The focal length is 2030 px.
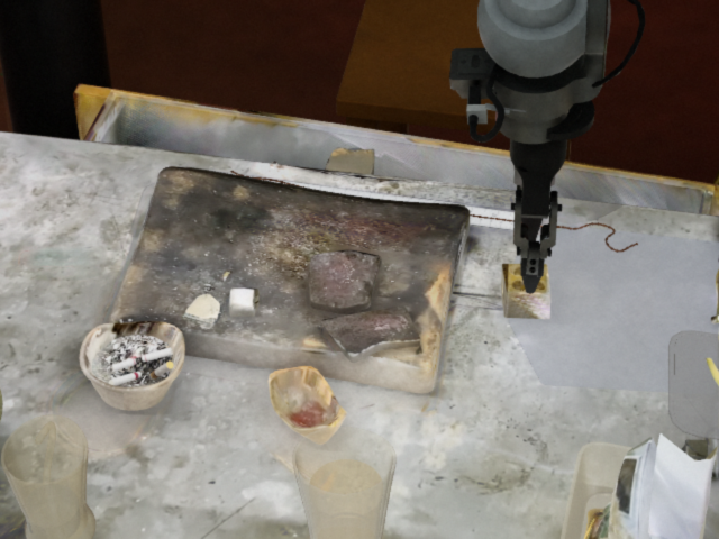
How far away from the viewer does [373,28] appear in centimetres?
289.5

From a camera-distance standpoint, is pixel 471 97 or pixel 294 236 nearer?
pixel 471 97

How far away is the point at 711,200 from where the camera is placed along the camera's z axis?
221.8 centimetres

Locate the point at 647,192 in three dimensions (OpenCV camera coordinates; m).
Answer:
(0.319, -0.085, 2.251)

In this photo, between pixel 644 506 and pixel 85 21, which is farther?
pixel 85 21

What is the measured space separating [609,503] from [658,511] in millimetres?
79

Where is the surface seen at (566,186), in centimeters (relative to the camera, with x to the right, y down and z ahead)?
(23.2, -9.2, 227.6)

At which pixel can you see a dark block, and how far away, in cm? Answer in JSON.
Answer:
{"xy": [388, 329], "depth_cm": 181.6}

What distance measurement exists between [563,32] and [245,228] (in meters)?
0.445

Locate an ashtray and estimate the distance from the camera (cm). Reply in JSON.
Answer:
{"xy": [98, 367], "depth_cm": 181.4}

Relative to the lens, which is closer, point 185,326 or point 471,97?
point 471,97

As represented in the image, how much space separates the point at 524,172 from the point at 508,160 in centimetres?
52.0

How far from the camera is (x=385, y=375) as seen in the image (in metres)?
1.812

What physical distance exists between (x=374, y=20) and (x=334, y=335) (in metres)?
1.171

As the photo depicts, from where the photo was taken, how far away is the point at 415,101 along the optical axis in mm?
2781

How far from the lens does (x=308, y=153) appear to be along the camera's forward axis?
2342 mm

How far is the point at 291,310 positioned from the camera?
6.081ft

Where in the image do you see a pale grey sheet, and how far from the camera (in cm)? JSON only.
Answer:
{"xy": [576, 344], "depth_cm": 185.9}

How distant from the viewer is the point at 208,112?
2342 millimetres

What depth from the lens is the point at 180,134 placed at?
93.59 inches

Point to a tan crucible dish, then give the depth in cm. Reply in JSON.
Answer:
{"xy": [310, 395], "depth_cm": 180.3}
